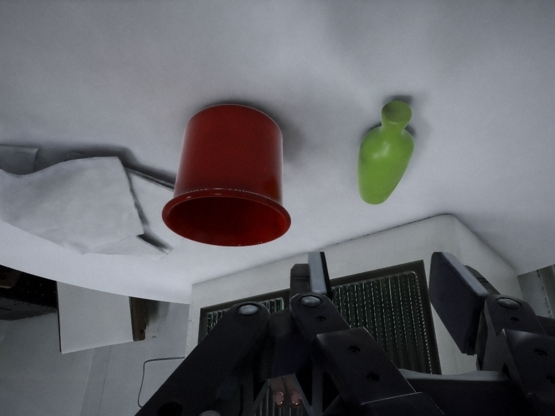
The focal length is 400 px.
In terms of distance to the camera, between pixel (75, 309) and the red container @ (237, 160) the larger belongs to pixel (75, 309).
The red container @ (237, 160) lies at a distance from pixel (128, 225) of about 229 millimeters.
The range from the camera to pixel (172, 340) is 1157 millimeters.
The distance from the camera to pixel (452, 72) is 268 millimeters.
